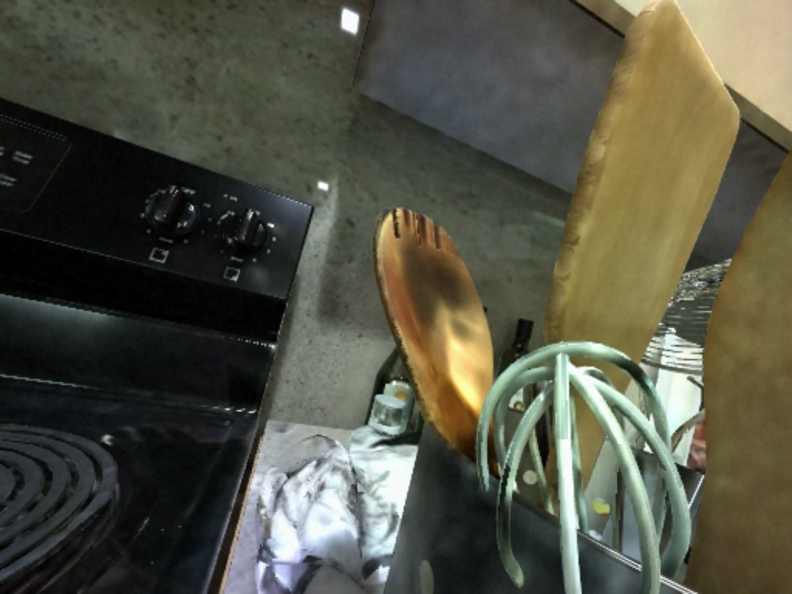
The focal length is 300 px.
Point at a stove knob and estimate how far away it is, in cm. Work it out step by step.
Position in the image: (180, 215)
Endpoints: (154, 230), (190, 198)
Span in the image = sqrt((190 - 154)^2 + (230 - 198)^2) = 48 px
Actual span ≈ 5.1 cm
Distance from the camera = focal length * actual span / span in the image = 300 * 5.1 / 48 = 31.9 cm
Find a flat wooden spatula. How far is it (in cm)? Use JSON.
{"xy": [644, 248], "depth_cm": 7.9}
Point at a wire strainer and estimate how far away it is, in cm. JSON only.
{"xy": [716, 265], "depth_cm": 19.9}
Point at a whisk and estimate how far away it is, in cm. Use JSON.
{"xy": [549, 367], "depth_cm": 6.1}
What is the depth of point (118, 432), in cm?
28.3
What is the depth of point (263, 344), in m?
0.379
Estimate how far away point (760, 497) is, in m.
0.060
